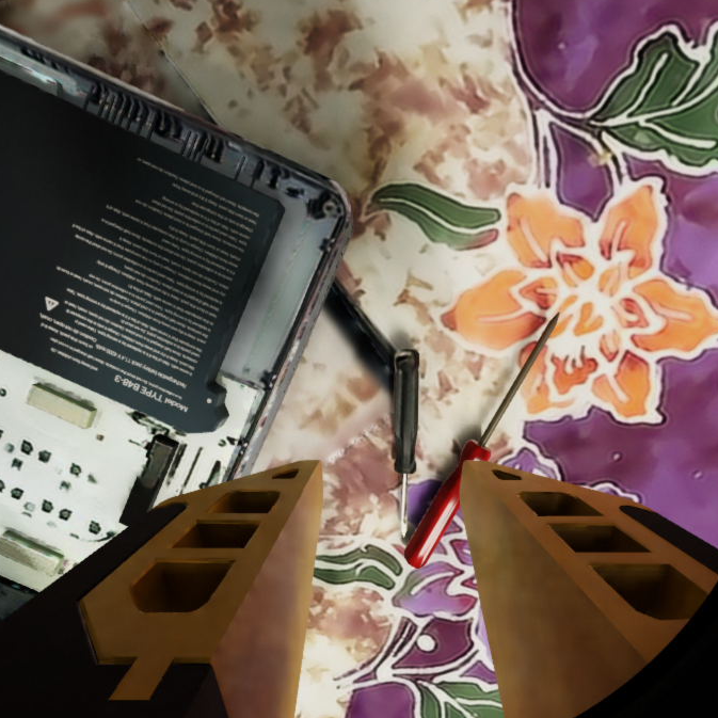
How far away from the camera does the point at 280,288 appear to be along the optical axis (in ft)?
0.445

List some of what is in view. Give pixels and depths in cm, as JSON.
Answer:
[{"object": "black handled screwdriver", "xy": [405, 385], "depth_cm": 14.7}, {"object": "red handled screwdriver", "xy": [442, 521], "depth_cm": 15.0}]

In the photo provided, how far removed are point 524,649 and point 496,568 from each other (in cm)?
1.4

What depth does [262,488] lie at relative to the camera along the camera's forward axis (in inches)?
3.02

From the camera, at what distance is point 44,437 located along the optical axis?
144 mm

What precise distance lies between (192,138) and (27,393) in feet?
0.364

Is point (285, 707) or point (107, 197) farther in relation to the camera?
point (107, 197)

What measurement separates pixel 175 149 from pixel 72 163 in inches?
1.26

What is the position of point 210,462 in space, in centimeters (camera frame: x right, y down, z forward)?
(-5.5, 3.8, 14.1)

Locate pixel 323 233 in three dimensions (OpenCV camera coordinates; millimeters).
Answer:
(-12, -44, 133)

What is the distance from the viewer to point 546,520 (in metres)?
0.062

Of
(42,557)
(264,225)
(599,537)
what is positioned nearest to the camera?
(599,537)

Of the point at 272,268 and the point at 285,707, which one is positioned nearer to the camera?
the point at 285,707

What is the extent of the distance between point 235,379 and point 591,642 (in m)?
0.124

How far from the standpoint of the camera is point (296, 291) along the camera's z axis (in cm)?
13.5

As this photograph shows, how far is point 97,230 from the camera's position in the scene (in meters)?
0.127

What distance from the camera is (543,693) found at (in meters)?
0.055

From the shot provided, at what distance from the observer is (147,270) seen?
0.128 m
